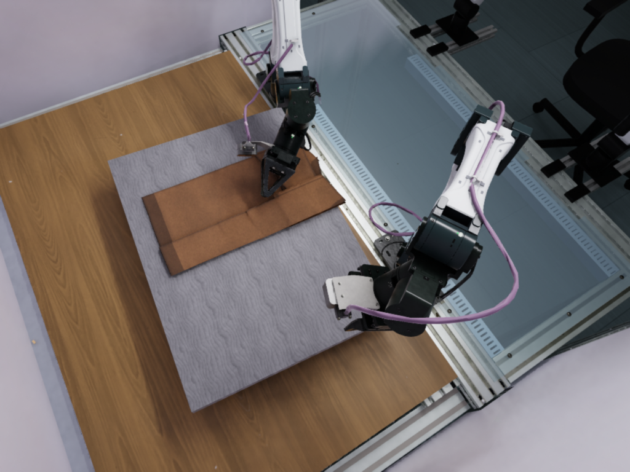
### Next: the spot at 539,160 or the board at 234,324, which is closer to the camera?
board at 234,324

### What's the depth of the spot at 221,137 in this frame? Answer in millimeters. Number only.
1059

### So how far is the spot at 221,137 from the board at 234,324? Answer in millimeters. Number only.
469

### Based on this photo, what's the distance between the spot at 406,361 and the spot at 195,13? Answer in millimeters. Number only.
1096

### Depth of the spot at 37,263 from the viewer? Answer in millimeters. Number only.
973

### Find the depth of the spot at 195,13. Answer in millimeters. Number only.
1233

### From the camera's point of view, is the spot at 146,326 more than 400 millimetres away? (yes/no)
yes

